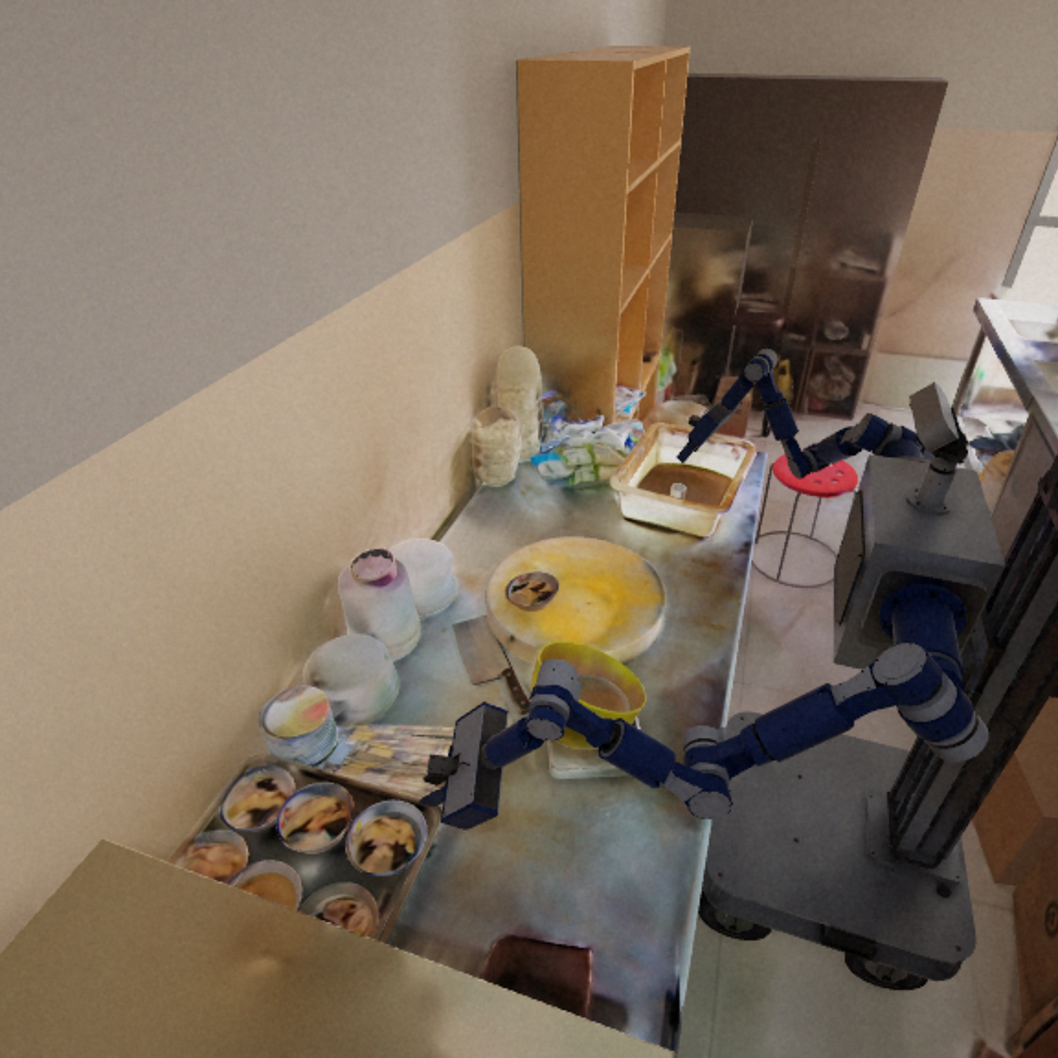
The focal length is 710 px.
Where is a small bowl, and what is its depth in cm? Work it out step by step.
Position in the image: (401, 827)
Edges: (361, 813), (411, 863)
Size in pixels = √((411 − 361)² + (863 − 813)²) = 71 px
True size ≈ 12.2 cm
Depth = focal length × true size ÷ size in pixels = 710 × 12.2 ÷ 71 = 122.0 cm
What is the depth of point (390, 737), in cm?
137.8
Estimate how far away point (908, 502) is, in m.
1.157
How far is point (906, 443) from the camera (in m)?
1.426
